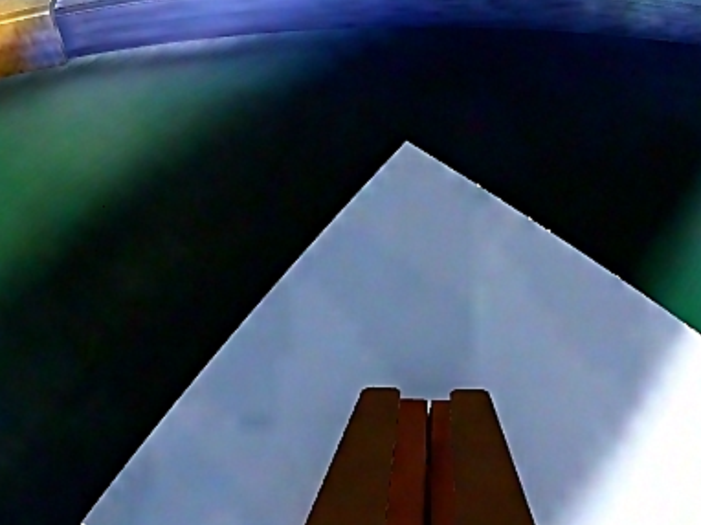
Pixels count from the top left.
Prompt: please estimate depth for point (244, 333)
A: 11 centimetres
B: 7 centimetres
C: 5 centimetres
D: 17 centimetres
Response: A

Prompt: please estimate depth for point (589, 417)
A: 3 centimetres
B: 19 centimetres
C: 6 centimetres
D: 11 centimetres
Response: D

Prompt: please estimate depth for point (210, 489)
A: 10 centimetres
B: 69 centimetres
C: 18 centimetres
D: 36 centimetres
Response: A

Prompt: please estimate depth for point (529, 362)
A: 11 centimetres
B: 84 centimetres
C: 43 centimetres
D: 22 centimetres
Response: A

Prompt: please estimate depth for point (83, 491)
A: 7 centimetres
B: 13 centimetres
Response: B

